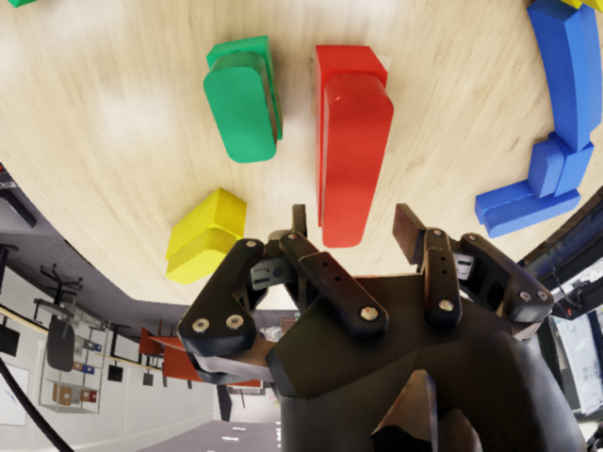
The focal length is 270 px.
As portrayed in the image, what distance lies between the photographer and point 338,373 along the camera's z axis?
0.204 ft

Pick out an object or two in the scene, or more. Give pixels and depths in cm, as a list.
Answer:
- long blue block (568, 69): 8.9 cm
- green block (242, 117): 12.7 cm
- red block (360, 121): 10.9 cm
- blue building block (500, 219): 21.7 cm

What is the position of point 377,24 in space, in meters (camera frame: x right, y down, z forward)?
(0.042, -0.110, 0.118)

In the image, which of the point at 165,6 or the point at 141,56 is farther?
the point at 141,56

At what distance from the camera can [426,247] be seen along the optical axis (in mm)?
112

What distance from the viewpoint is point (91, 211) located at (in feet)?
0.80

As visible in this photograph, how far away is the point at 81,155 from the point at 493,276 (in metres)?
0.30

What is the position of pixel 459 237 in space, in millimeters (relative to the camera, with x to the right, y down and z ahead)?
(203, 15, 312)

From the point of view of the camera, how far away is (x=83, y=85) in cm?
12.8

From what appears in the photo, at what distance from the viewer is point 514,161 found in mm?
198

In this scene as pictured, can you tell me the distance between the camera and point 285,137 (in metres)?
0.19

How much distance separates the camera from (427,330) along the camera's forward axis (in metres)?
0.07

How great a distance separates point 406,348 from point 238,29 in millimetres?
163

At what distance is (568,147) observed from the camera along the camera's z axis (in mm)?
148

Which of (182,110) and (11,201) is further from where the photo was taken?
(11,201)

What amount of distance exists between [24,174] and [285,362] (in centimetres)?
33.0

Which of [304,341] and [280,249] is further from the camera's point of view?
[280,249]

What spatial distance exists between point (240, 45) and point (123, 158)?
0.14 meters
